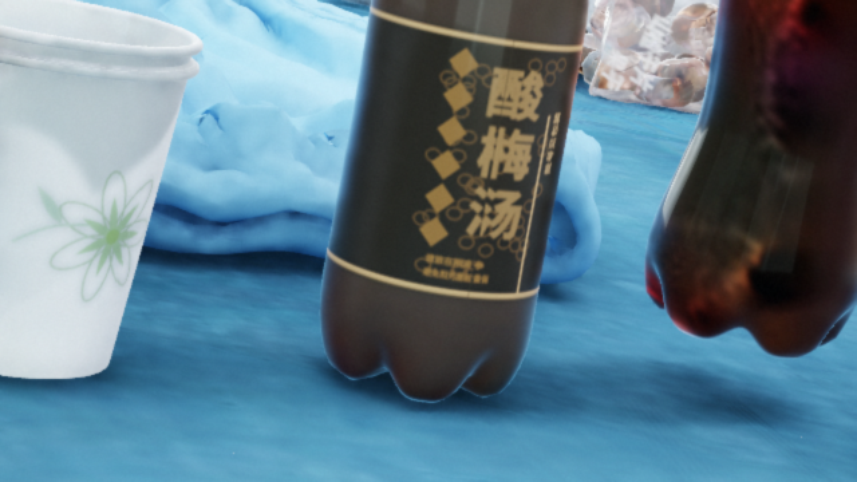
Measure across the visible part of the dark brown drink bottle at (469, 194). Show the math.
True span ~ 5.8 cm
Opposite edges: (341, 172), (552, 209)
Span in the image = sqrt((552 - 341)**2 + (209 - 172)**2) = 214 px
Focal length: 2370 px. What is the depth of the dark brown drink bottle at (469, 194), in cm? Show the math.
Depth = focal length * true span / span in the image = 2370 * 5.8 / 214 = 64.2 cm
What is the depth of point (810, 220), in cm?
67.3
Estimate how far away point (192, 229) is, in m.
0.750
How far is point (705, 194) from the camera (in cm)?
68.2
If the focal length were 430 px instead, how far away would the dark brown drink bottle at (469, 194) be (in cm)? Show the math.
Depth = focal length * true span / span in the image = 430 * 5.8 / 214 = 11.7 cm
